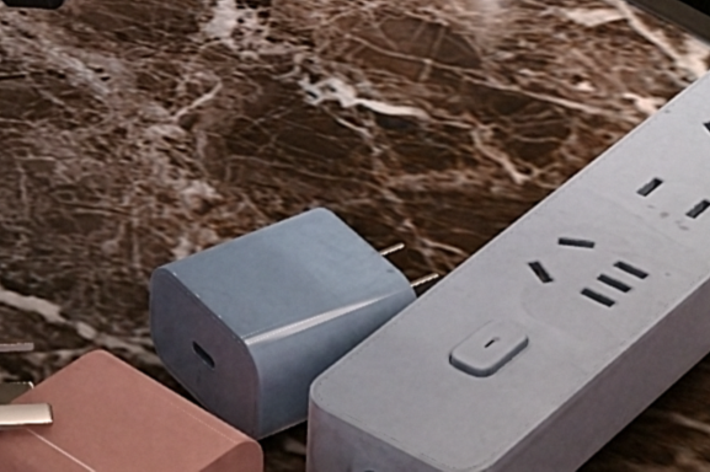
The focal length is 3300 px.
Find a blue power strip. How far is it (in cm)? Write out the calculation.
Pixel: (666, 259)
Edges: (532, 208), (671, 385)
Apparent size = √((671 - 532)² + (385 - 208)²) = 225 px
Actual size ≈ 4.9 cm
Depth = focal length · actual size / apparent size = 3300 · 4.9 / 225 = 71.9 cm
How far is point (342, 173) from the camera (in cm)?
77.8
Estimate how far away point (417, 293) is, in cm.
71.7
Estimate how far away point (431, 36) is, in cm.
82.9
